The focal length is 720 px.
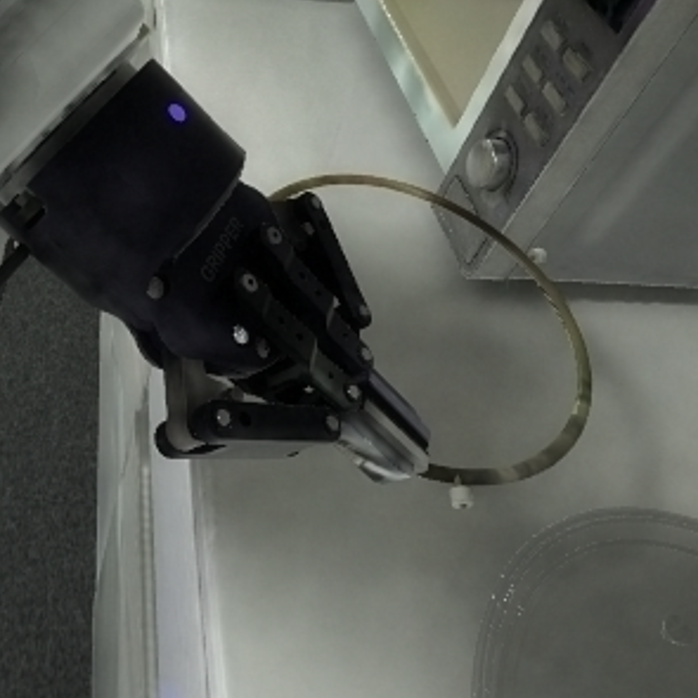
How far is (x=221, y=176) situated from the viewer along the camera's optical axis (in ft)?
0.691

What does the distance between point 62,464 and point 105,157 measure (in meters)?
1.201

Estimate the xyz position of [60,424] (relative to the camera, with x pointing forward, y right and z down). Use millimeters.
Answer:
(1311, -546, 137)

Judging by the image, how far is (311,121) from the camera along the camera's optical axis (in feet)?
1.940

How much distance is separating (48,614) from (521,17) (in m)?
1.082

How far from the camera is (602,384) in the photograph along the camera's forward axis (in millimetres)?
511

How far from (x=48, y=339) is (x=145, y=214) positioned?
1328mm

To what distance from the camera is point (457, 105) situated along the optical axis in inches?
23.55

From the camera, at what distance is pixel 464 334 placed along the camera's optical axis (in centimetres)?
49.7

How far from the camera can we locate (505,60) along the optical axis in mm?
497

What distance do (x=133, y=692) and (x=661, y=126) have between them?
0.543 metres

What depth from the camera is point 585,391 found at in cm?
35.9

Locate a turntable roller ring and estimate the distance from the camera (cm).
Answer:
(519, 469), 31.7 cm

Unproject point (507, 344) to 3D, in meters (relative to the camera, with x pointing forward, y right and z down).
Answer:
(0.505, 0.097, -0.009)

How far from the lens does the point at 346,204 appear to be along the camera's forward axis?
539mm
